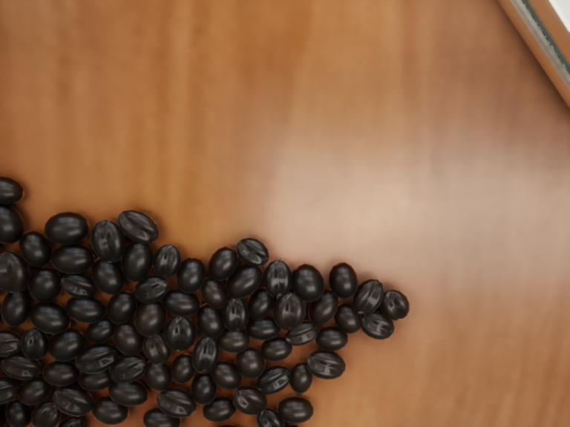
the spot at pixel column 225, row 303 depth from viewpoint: 5.5 in
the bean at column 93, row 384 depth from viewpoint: 5.5 in
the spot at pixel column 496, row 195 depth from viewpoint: 5.5 in
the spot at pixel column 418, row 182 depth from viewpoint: 5.4 in
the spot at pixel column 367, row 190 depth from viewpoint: 5.4 in
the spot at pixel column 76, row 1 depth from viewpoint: 4.6 in
